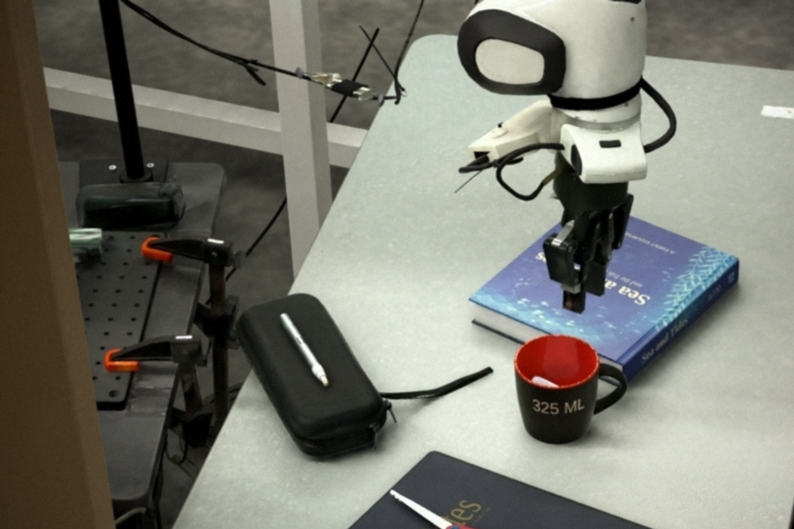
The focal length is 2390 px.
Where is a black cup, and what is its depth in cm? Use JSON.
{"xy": [547, 424], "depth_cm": 249.0}
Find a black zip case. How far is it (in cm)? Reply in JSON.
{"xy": [338, 421], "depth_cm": 247.7}
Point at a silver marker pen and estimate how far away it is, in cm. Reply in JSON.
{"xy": [321, 376], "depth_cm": 251.4}
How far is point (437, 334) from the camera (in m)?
2.667
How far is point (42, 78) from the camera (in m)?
0.848
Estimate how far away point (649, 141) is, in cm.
296.4
